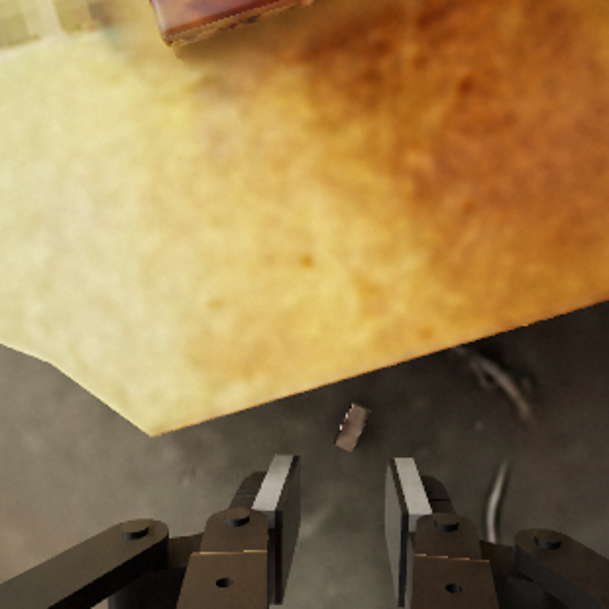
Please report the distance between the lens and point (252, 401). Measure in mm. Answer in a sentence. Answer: The camera is 133mm from point (252, 401).
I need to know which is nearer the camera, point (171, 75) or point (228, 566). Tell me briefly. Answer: Point (228, 566), it seems.
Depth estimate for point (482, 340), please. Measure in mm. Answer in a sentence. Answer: It's 178mm away.
